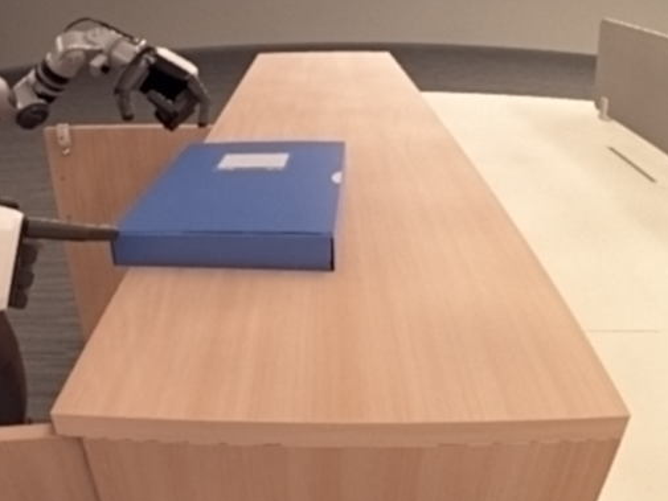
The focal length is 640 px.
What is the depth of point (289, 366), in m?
0.473
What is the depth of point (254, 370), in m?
0.471
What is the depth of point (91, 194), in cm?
138.0
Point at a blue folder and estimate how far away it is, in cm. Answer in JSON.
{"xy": [196, 228], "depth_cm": 60.9}
